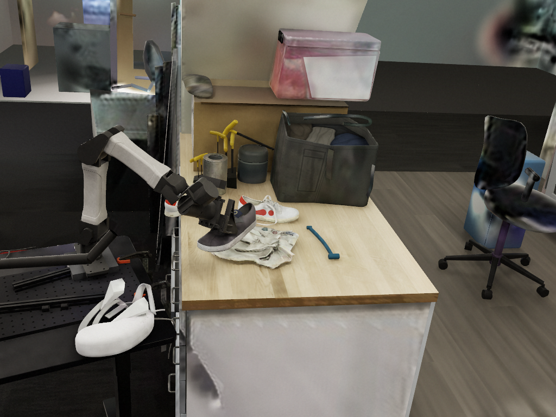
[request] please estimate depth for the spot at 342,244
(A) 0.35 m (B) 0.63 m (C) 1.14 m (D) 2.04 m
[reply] (D)
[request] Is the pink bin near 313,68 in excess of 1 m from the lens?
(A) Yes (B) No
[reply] (A)
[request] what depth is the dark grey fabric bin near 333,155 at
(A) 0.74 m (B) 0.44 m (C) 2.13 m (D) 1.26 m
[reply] (C)
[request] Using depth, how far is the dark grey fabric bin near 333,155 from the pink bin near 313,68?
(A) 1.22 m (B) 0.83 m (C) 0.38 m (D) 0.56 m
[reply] (D)
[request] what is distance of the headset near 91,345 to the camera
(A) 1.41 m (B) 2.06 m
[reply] (A)
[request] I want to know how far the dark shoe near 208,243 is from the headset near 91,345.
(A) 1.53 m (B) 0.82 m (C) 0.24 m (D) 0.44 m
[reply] (D)
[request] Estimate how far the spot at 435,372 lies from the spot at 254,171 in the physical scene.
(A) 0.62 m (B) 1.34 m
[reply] (B)
